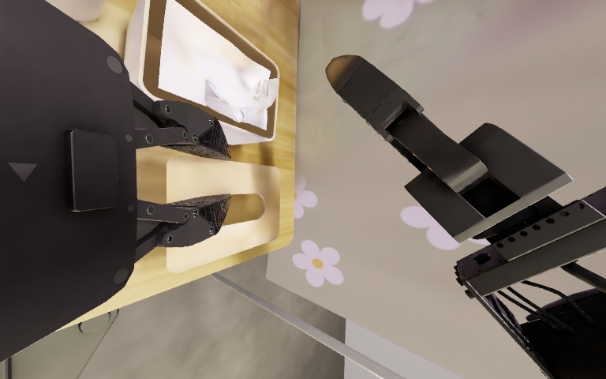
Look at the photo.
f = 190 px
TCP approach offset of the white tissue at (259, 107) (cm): 4.0
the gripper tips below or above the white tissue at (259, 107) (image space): below
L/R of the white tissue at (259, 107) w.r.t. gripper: right
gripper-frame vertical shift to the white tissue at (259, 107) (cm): 8.4 up
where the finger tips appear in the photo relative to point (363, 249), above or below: above
